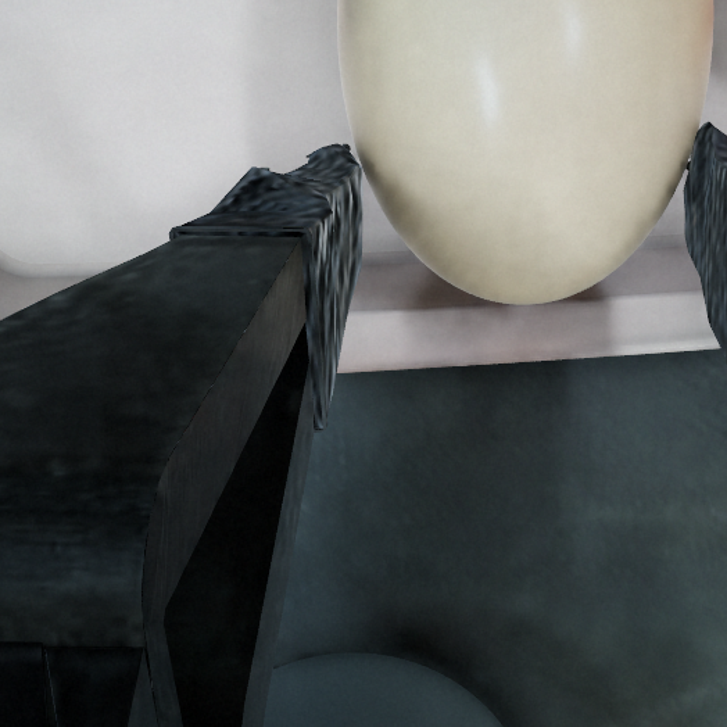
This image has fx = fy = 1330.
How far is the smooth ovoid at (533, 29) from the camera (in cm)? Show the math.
Physical span ≈ 4.0 cm
Endpoints: (337, 29), (713, 29)
Span in the image = 713 − 337 = 376 px
Depth = focal length × physical span ÷ span in the image = 1330 × 4.0 ÷ 376 = 14.1 cm
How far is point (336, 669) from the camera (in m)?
0.182
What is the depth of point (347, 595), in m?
0.188
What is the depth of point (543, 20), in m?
0.130
